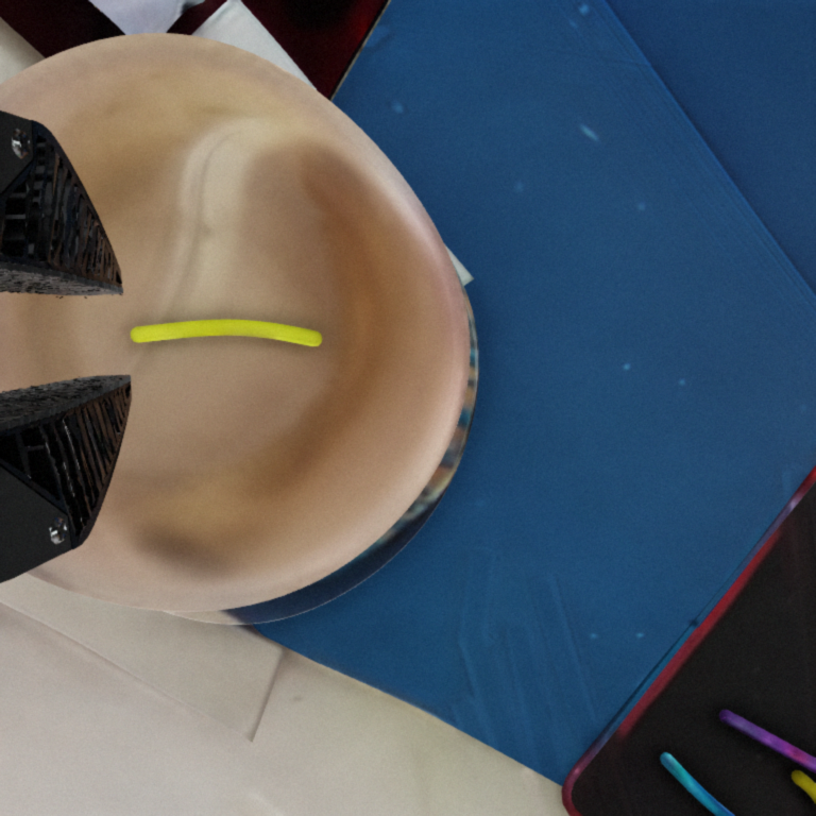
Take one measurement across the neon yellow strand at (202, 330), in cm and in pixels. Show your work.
Physical size ≈ 7.3 cm
Edges: (131, 329), (320, 334)
Size in pixels = √((320 - 131)² + (334 - 329)²) = 189 px
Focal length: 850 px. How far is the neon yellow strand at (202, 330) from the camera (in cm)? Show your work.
Depth = focal length × physical size / size in pixels = 850 × 7.3 / 189 = 32.8 cm
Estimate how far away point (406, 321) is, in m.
0.31
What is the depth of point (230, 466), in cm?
35.4
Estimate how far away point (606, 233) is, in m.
0.37
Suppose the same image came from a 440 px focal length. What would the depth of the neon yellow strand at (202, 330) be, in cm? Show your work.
Depth = focal length × physical size / size in pixels = 440 × 7.3 / 189 = 17.0 cm
